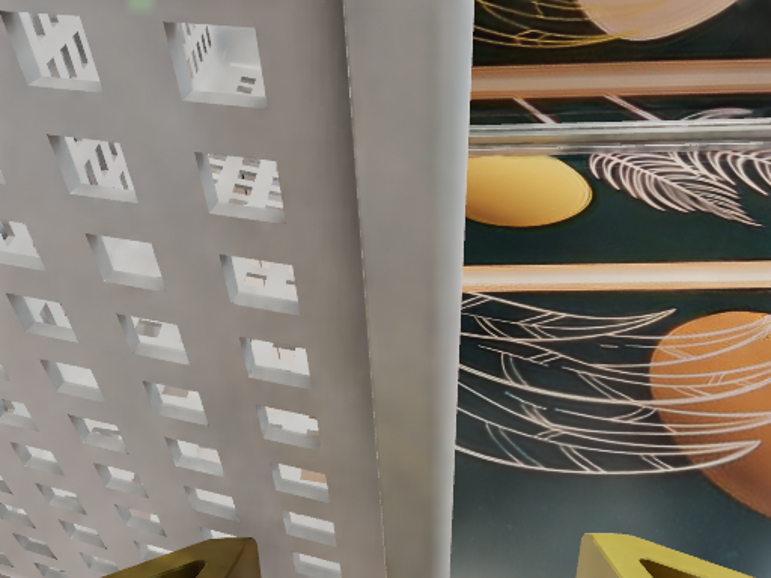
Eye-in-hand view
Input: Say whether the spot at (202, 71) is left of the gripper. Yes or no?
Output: Yes.
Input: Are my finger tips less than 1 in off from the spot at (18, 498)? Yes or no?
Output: No.
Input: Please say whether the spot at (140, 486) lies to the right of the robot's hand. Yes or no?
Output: No.
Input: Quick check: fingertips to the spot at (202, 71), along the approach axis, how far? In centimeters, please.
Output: 27.0
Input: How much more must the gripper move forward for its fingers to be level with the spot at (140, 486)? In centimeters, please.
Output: 1.1
